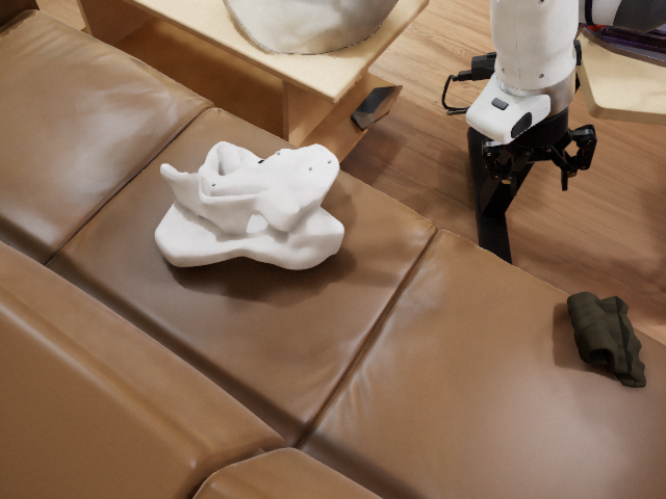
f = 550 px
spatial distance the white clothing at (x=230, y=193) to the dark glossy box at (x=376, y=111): 81.5 cm.
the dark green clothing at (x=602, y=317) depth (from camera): 93.4 cm.
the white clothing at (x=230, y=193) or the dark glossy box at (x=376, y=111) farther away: The dark glossy box.
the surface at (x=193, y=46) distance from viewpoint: 183.3 cm.
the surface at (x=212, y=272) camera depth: 101.7 cm.
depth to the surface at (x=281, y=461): 60.4 cm.
